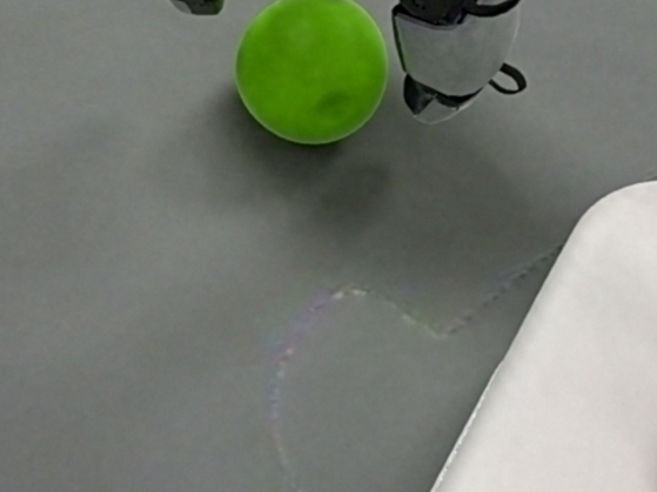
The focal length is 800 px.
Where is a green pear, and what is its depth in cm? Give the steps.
Pixel: (306, 45)
Opposite edges: (235, 67), (387, 67)
Size in pixels = 387 − 235 = 152 px
True size ≈ 6.1 cm
Distance from the camera = focal length × true size / size in pixels = 800 × 6.1 / 152 = 32.1 cm
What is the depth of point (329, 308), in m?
0.28
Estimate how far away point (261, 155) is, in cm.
33.8
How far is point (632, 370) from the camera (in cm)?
16.4
